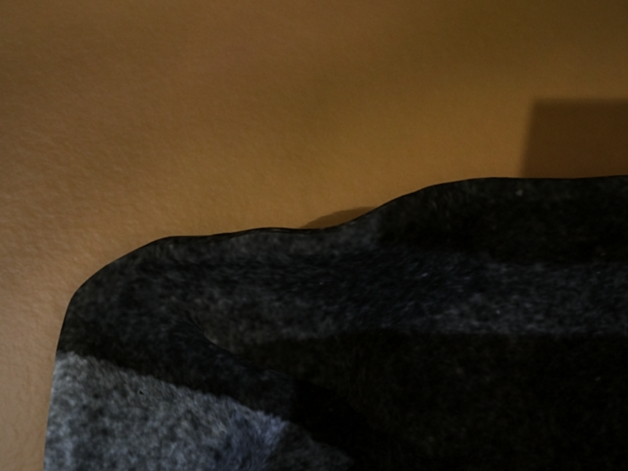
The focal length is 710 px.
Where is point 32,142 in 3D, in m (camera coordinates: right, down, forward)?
(-0.068, -0.023, 0.171)

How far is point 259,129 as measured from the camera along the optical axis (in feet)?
0.568

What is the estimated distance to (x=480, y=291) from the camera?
0.115 metres

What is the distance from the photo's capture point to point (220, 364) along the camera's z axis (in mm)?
125

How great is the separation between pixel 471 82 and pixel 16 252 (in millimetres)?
118

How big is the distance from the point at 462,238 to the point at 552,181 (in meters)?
0.016

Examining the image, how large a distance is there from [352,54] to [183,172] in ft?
0.167

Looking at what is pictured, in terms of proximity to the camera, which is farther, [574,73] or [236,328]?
[574,73]

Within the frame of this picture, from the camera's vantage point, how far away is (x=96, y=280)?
11.5 centimetres

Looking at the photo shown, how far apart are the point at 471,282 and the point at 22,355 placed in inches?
4.32

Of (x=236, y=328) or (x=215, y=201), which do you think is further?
(x=215, y=201)

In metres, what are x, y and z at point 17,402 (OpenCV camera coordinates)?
(-0.069, 0.039, 0.166)

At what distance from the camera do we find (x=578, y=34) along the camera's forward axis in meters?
0.179

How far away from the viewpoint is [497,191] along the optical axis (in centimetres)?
10.2

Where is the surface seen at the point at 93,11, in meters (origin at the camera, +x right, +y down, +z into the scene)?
(-0.055, -0.056, 0.175)

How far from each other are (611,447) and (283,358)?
66 mm

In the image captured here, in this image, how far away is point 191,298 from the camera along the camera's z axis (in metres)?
0.114

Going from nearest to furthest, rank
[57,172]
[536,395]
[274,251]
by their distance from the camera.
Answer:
[274,251] < [536,395] < [57,172]

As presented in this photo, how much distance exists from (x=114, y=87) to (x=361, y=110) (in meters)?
0.061

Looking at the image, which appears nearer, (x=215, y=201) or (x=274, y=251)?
(x=274, y=251)

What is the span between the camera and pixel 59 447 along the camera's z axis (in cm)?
10.4

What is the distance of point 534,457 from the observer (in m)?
0.126

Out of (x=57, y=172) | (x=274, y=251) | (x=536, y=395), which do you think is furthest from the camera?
(x=57, y=172)
